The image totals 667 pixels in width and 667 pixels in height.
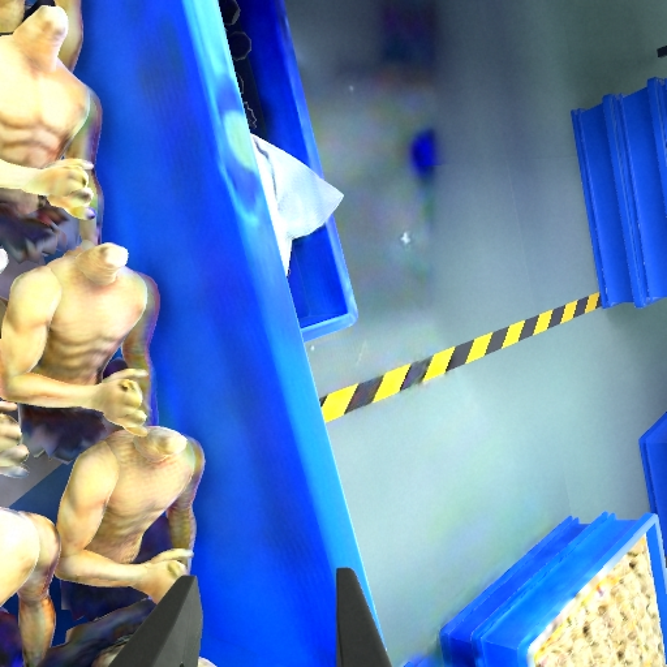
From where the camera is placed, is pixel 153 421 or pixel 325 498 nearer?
pixel 325 498

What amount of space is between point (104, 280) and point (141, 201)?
0.053 m

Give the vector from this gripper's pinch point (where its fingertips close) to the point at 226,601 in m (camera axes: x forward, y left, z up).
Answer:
(0.234, 0.049, -0.103)

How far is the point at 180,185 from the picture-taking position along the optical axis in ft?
0.973

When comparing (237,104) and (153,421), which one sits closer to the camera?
(237,104)

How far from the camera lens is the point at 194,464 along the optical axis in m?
0.326

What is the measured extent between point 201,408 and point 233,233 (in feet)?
0.323

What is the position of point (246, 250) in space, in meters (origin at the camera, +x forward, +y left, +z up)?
(0.281, 0.039, 0.038)

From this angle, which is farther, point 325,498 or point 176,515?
point 176,515

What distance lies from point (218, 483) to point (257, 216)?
0.145 m

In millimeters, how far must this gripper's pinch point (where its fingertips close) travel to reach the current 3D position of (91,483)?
183

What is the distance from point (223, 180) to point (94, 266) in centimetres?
6.9

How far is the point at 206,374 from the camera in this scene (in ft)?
1.039

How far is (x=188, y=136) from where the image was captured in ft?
0.939

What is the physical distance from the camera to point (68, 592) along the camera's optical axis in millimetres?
300

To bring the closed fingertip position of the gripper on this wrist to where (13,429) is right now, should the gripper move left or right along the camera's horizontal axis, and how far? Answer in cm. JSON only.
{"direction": "left", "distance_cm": 11.0}

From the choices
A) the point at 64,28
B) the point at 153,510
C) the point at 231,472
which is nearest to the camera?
the point at 64,28

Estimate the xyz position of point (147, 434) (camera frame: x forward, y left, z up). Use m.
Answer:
(0.281, 0.084, -0.046)

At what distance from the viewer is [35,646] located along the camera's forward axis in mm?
281

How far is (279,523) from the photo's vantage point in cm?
31.0

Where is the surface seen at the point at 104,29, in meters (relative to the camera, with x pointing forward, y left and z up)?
(0.305, 0.113, 0.150)

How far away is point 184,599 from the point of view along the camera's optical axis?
0.110m

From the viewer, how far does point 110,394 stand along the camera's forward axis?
0.912 feet

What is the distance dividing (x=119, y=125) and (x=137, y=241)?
59 millimetres

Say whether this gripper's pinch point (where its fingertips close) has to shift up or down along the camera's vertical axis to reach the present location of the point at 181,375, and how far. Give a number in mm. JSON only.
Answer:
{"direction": "up", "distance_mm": 28}

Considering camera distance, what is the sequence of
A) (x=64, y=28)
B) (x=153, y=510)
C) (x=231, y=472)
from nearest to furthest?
1. (x=64, y=28)
2. (x=153, y=510)
3. (x=231, y=472)

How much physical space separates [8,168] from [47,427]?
11.9 cm
